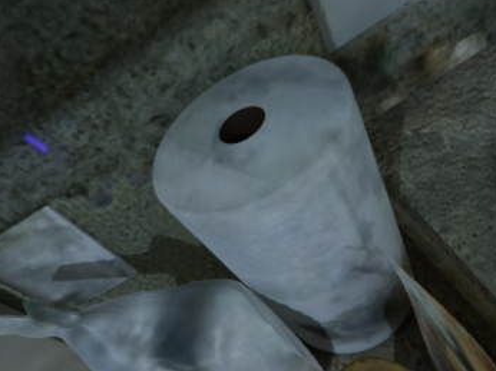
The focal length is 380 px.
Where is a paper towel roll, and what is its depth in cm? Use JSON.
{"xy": [275, 141], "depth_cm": 25.8}
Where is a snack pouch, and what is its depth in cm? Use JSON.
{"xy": [445, 345], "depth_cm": 25.0}
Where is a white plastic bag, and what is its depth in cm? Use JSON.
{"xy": [184, 337], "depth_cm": 31.7}
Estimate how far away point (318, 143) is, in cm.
23.7
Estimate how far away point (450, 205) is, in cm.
34.8
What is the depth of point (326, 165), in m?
0.23
